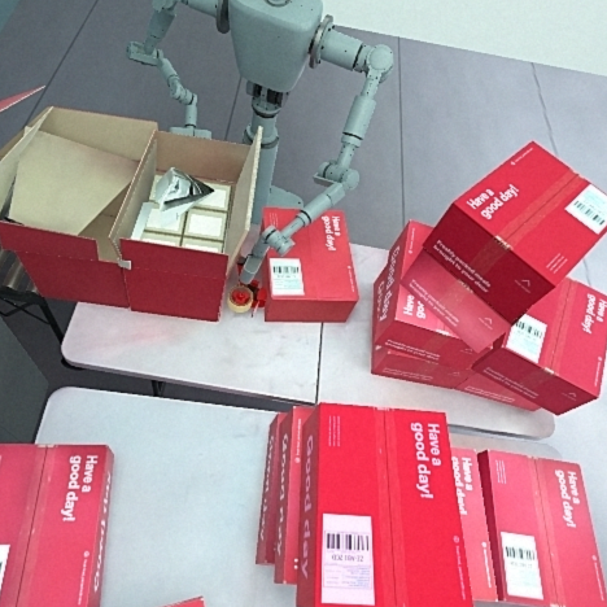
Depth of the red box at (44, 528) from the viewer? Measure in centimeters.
114 cm
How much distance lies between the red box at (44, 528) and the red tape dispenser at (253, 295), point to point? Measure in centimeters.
98 cm
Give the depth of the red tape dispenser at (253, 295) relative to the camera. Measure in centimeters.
177 cm
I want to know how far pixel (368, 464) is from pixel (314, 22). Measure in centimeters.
134 cm
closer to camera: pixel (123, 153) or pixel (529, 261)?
pixel (529, 261)
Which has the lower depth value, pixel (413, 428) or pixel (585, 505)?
pixel (413, 428)
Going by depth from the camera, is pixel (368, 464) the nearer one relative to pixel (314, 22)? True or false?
true
